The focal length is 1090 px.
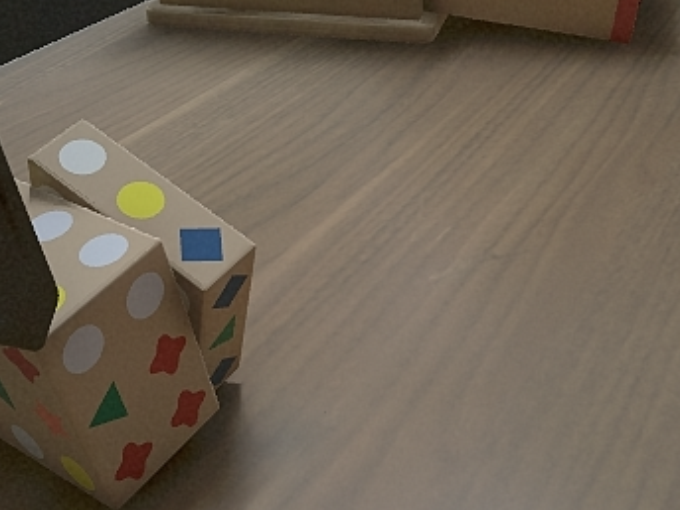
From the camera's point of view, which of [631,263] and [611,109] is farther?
[611,109]

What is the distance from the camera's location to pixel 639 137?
16.94 inches

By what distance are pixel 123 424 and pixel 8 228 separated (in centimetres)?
6.8

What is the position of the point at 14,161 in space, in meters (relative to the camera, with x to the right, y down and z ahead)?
(-0.126, -0.036, 0.424)

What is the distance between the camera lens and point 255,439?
0.906 feet

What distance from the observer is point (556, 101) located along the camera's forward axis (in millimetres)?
463

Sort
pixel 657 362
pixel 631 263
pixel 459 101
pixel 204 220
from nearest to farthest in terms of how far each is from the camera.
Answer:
pixel 204 220, pixel 657 362, pixel 631 263, pixel 459 101

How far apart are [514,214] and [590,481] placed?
5.35 inches

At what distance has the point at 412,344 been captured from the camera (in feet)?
1.02

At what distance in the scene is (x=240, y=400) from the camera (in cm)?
29.0

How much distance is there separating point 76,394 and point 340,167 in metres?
0.20

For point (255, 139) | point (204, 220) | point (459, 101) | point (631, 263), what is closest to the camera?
point (204, 220)

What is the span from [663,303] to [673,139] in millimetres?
122

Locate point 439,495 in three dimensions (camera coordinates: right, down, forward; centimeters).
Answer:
(2.4, 5.7, 25.7)

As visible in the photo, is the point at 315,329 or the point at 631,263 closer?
the point at 315,329

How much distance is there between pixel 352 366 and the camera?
30.2 cm

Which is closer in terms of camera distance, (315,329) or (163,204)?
(163,204)

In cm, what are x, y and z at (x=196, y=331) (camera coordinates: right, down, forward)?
(-3.4, 1.8, 25.6)

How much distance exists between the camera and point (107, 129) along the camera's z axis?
1.472 ft

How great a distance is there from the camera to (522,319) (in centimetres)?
32.1

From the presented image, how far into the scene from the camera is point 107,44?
53.9 cm

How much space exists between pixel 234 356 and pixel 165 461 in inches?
1.42

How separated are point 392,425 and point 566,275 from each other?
0.304 feet
